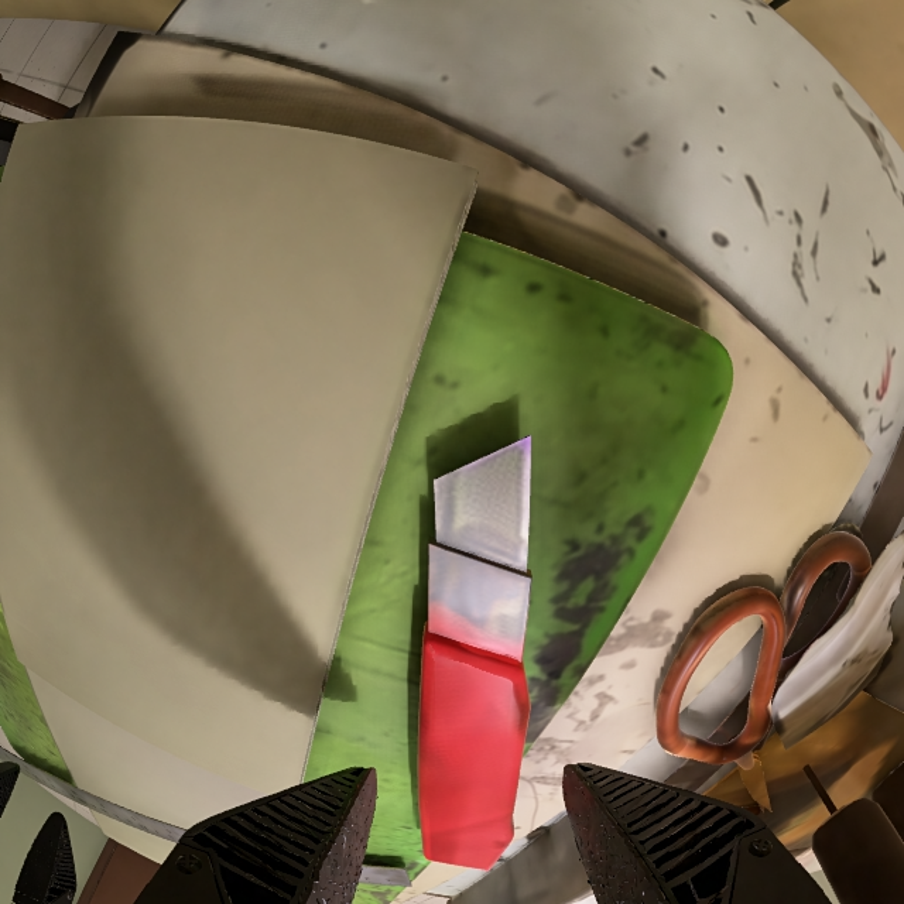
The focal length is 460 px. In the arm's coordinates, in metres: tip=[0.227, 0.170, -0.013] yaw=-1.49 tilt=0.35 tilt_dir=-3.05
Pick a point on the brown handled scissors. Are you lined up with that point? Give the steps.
Brown handled scissors: pixel (845, 547)
Where the gripper would land: (469, 764)
Gap right in the picture ≈ 0.124 m
Gap up in the picture ≈ 0.048 m
Picture right, in the arm's axes = (cos(yaw), sin(yaw)) = (cos(-1.49), sin(-1.49)) = (0.081, -0.997)
Picture up, in the arm's axes = (-sin(yaw), cos(yaw)) = (0.997, 0.081)
Move = gap right × picture right + gap up × picture up = 0.124 × (0.081, -0.997) + 0.048 × (0.997, 0.081) = (0.058, -0.120) m
New position = tip + move = (0.227, 0.170) + (0.058, -0.120) = (0.285, 0.050) m
Length of the move = √(0.058² + (-0.120)²) = 0.133 m
Lined up (within 0.02 m)? 0.133 ≥ 0.02, so no
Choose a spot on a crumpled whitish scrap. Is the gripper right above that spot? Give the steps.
Crumpled whitish scrap: pixel (841, 681)
Where the gripper would land: (469, 764)
Gap right in the picture ≈ 0.161 m
Gap up in the picture ≈ -0.021 m (measured in the arm's xy plane; from this camera angle, the point appears above the landing spot)
Picture right, in the arm's axes = (cos(yaw), sin(yaw)) = (cos(-1.49), sin(-1.49)) = (0.081, -0.997)
Picture up, in the arm's axes = (-sin(yaw), cos(yaw)) = (0.997, 0.081)
Move = gap right × picture right + gap up × picture up = 0.161 × (0.081, -0.997) + (-0.021) × (0.997, 0.081) = (-0.008, -0.162) m
New position = tip + move = (0.227, 0.170) + (-0.008, -0.162) = (0.219, 0.008) m
Length of the move = √((-0.008)² + (-0.162)²) = 0.162 m
Lined up (within 0.02 m)? 0.162 ≥ 0.02, so no
